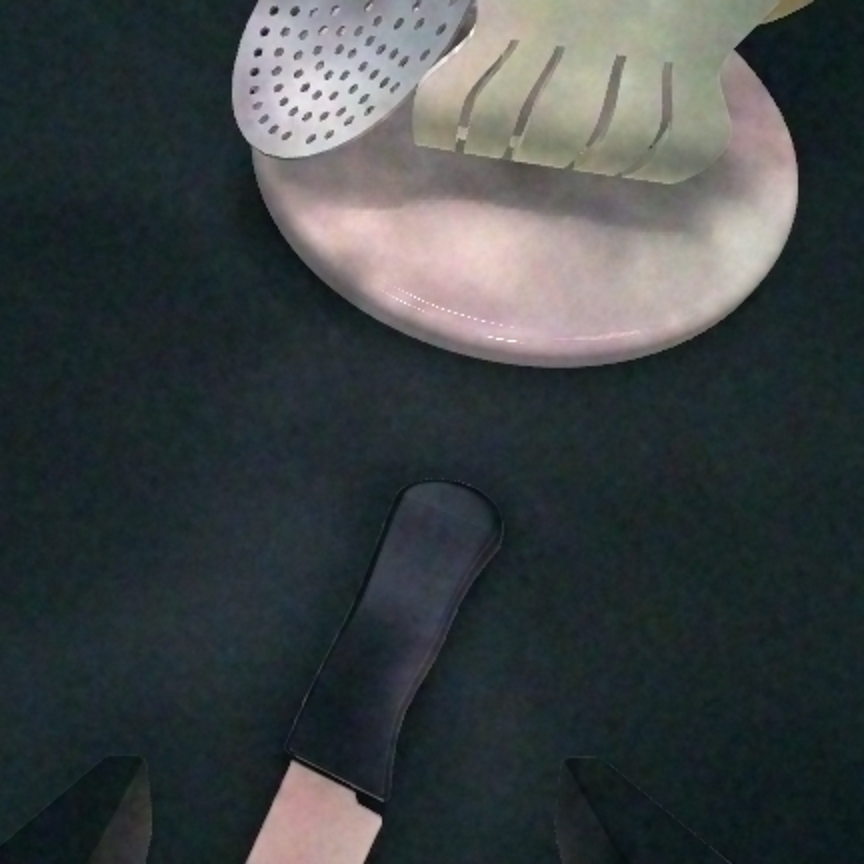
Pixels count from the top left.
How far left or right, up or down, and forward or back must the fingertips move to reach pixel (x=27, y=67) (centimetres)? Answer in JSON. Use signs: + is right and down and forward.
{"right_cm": -8.7, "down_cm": -10.6, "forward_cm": 14.1}
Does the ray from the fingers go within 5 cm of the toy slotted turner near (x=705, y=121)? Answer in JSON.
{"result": false}
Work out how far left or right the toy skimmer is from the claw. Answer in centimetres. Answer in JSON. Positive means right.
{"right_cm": 0.8}
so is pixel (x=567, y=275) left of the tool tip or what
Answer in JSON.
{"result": false}
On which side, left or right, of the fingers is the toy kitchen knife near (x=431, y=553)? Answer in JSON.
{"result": "right"}
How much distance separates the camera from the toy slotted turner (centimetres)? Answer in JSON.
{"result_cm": 11.2}
